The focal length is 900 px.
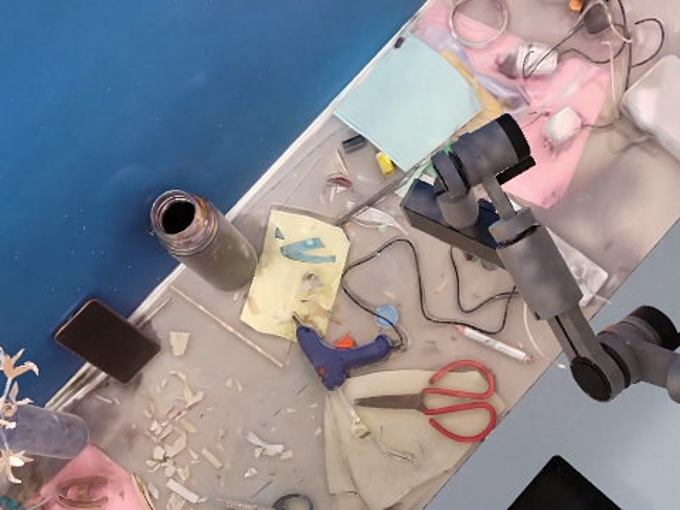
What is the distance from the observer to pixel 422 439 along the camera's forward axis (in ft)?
4.033

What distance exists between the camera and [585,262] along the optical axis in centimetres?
123.2

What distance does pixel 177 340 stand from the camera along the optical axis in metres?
1.324

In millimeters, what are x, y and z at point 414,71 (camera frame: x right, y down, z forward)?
(114, -280, 1370)

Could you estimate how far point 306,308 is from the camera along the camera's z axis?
130.7 cm

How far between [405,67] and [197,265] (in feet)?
1.501

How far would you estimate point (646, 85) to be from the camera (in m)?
1.279

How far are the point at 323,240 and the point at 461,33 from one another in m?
0.390

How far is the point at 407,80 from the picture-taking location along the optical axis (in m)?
1.367

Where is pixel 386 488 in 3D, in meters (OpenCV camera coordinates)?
(0.062, 0.316, 1.217)

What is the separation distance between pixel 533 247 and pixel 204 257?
43.5 centimetres

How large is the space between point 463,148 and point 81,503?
29.75 inches

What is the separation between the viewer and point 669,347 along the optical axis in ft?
3.236

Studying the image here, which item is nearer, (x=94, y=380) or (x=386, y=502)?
(x=386, y=502)

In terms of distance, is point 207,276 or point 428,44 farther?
point 428,44

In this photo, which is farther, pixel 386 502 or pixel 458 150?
pixel 386 502

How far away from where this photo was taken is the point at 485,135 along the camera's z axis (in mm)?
958
